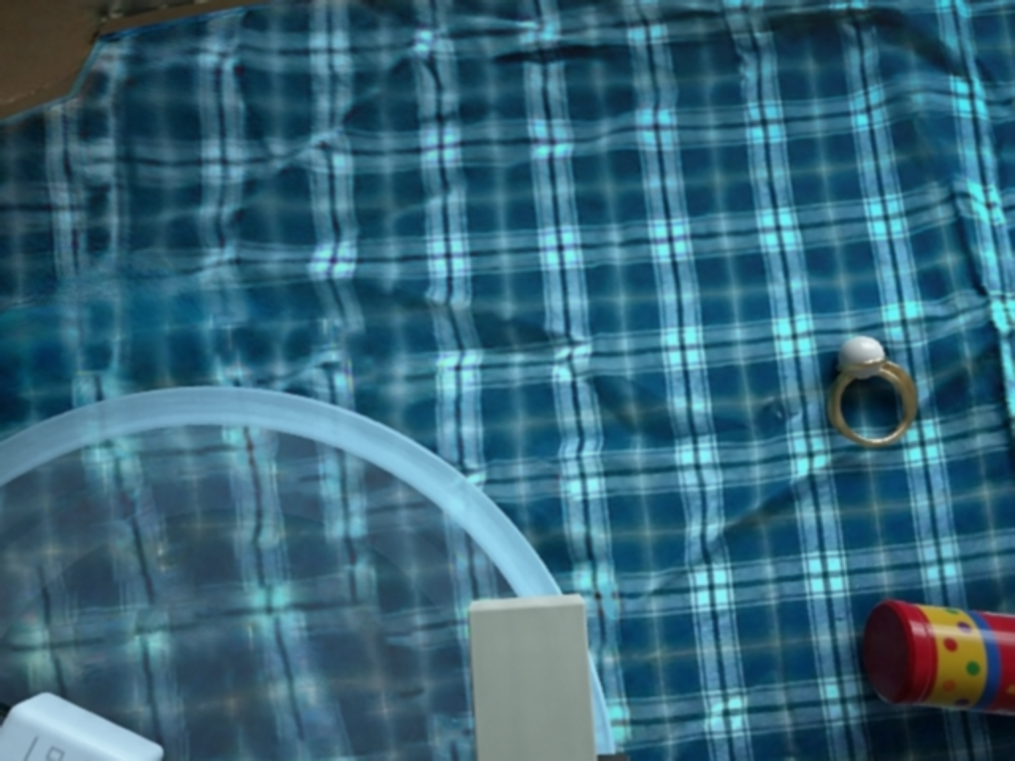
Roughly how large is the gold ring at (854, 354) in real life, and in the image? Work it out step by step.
True size: about 3.0 cm
Opposite edges: (862, 445), (884, 354)
Size in pixels = sqrt((884 - 862)^2 + (445 - 354)^2) = 94 px
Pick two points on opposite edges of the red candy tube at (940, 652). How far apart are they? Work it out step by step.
True size: about 2.9 cm
Opposite edges: (935, 706), (945, 607)
Size in pixels = sqrt((945 - 935)^2 + (706 - 607)^2) = 100 px
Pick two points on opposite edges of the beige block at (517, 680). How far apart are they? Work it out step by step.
True size: about 2.8 cm
Opposite edges: (471, 684), (591, 676)
Size in pixels = sqrt((591 - 471)^2 + (684 - 676)^2) = 120 px
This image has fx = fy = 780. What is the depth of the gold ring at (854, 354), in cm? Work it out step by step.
Depth = focal length * true size / size in pixels = 780 * 3.0 / 94 = 24.9 cm
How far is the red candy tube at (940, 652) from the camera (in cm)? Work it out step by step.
Depth = focal length * true size / size in pixels = 780 * 2.9 / 100 = 22.6 cm
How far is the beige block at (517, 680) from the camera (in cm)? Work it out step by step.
Depth = focal length * true size / size in pixels = 780 * 2.8 / 120 = 18.2 cm
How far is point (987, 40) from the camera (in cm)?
27.9
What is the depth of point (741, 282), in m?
0.27
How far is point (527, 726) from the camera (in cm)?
17.9
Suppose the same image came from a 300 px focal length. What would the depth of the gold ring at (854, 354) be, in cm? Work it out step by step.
Depth = focal length * true size / size in pixels = 300 * 3.0 / 94 = 9.6 cm
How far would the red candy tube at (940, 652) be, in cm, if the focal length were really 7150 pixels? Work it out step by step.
Depth = focal length * true size / size in pixels = 7150 * 2.9 / 100 = 207.3 cm
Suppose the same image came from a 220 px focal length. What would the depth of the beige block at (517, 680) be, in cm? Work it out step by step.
Depth = focal length * true size / size in pixels = 220 * 2.8 / 120 = 5.1 cm
